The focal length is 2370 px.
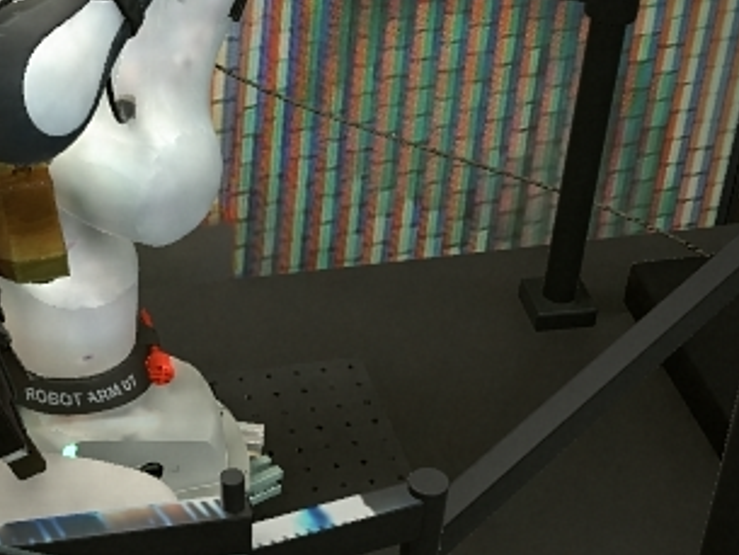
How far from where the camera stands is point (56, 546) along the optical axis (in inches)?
49.96

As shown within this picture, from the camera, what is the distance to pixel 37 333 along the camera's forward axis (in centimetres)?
180.3

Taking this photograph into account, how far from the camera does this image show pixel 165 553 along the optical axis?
129.3 centimetres

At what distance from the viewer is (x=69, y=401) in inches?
72.22

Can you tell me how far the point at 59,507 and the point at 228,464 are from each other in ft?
1.055

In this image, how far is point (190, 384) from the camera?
193.0 centimetres

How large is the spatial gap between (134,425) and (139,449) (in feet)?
0.074

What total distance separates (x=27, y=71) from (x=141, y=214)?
0.926ft

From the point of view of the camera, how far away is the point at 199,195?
1692mm

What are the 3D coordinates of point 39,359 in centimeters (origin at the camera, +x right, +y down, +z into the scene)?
(-25.3, 6.3, 181.7)

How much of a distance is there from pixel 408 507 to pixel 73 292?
51.6cm

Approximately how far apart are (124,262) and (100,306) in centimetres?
4.1

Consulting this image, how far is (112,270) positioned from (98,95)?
1.173 ft

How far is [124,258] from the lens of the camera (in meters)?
1.814

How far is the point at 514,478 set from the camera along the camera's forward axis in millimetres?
1435

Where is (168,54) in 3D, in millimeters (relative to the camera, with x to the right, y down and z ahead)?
(-144, -160, 1707)

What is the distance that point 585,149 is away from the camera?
2.129 meters

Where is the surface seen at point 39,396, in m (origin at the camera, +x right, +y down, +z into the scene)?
(-0.255, 0.092, 1.833)
